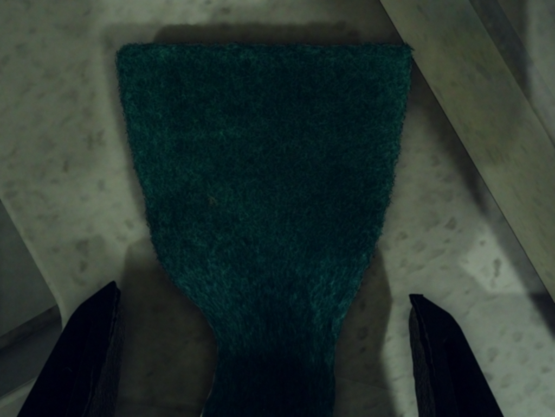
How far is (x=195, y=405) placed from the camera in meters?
0.147

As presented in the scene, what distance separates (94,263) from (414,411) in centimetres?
8.1

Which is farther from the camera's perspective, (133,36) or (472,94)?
(133,36)

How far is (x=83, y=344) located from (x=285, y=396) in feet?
0.130

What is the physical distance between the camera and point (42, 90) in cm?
14.9

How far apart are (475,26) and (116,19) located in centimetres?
8.3

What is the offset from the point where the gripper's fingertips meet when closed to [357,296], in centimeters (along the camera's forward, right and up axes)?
(1.7, 2.2, 0.1)

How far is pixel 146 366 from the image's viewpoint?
0.482 feet

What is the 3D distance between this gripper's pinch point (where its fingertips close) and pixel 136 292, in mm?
34

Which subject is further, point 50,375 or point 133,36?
point 133,36

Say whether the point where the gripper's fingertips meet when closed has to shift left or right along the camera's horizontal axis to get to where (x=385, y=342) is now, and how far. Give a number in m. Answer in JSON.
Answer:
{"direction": "right", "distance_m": 0.028}

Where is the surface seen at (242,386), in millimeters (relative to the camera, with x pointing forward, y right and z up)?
(123, -7, -34)

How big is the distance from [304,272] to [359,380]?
0.123 ft

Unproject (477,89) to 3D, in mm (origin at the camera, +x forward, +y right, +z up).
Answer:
(122, 38, 23)

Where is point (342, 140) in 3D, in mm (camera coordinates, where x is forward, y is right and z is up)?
(123, 13, 13)

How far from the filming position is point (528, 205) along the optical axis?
0.130m

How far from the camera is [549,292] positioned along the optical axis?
0.478ft

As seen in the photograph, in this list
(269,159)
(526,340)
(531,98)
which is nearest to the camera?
(531,98)

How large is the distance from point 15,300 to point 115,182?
0.784ft

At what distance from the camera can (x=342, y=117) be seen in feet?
0.405

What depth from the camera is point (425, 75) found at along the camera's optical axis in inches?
5.76

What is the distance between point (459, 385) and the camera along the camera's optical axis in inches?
4.59

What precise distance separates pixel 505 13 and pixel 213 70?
5.4 centimetres

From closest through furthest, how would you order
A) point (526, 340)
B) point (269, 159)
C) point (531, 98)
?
point (531, 98) < point (269, 159) < point (526, 340)

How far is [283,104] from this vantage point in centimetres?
12.4

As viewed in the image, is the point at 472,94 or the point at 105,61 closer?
the point at 472,94

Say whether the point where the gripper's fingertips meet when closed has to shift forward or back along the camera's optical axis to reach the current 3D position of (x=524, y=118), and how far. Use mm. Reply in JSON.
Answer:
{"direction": "back", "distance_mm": 20}
